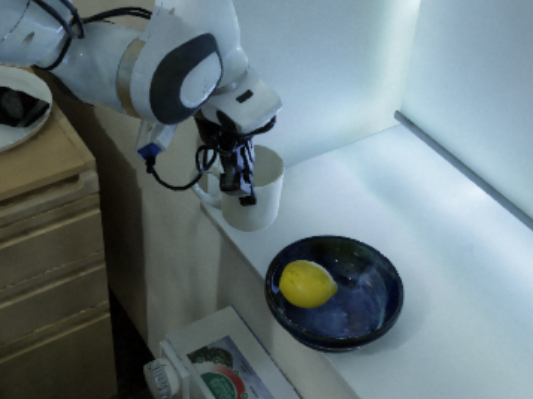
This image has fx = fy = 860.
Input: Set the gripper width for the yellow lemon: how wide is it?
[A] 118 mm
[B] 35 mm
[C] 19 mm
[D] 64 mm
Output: [D]
